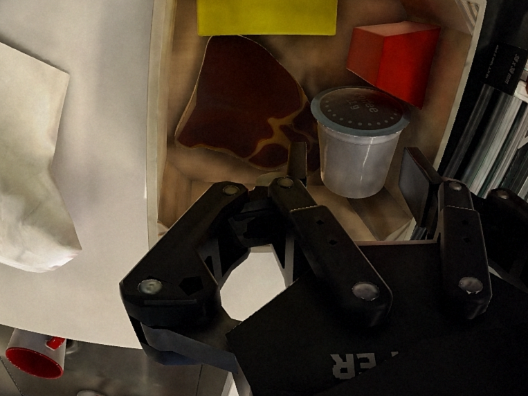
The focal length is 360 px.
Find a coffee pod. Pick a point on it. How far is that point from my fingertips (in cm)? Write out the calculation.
Where the fingertips would meet: at (353, 160), depth ≈ 17.0 cm
Coffee pod: at (350, 147), depth ≈ 16.5 cm
Forward = object depth − fingertip depth = 16.5 − 17.0 = -0.5 cm
Right of the fingertips ≈ -0.2 cm
Down from the fingertips ≈ -0.6 cm
Straight-line distance = √(forward² + right² + down²) = √((-0.5)² + (-0.2)² + (-0.6)²) = 0.8 cm
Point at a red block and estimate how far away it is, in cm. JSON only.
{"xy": [389, 61], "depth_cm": 15.4}
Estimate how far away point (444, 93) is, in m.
0.154
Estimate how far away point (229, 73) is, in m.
0.169
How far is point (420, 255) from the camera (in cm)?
9.2
